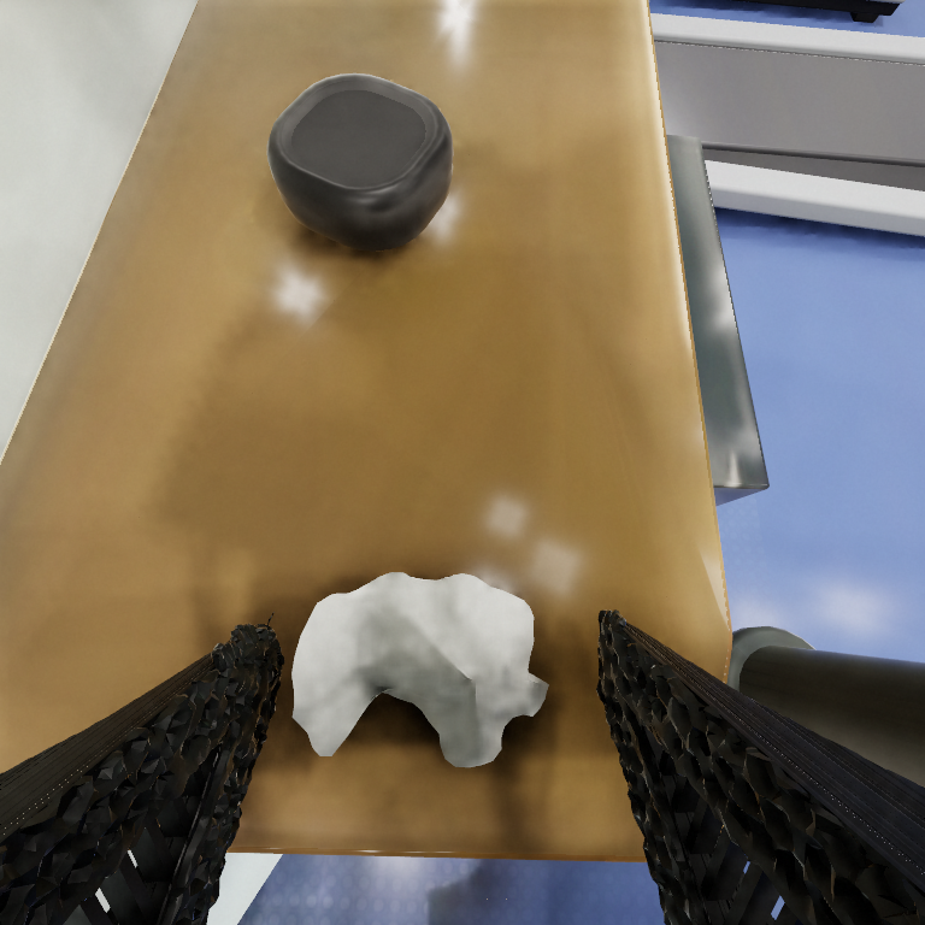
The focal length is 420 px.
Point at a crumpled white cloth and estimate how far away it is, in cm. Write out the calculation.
Location: (407, 646)
Endpoints: (295, 657), (534, 676)
Apparent span = √((534 − 295)² + (676 − 657)²) = 240 px
Physical span ≈ 5.2 cm
Distance from the camera = focal length × physical span / apparent span = 420 × 5.2 / 240 = 9.1 cm
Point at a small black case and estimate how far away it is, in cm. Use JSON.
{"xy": [383, 187], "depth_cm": 12.4}
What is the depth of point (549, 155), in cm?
16.2
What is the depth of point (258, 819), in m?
0.09
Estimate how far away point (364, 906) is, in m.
0.82
